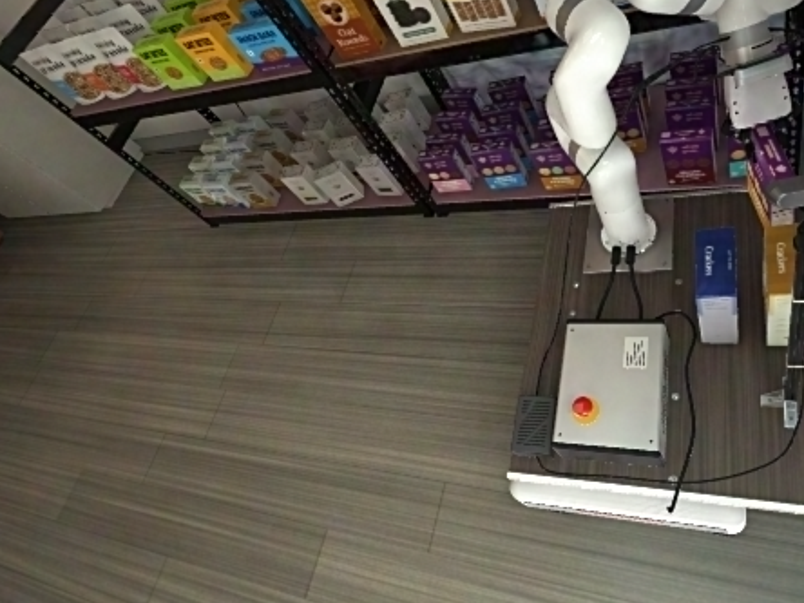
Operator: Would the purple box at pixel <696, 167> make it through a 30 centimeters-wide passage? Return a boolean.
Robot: True
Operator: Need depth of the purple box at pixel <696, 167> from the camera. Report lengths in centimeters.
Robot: 170 centimeters.
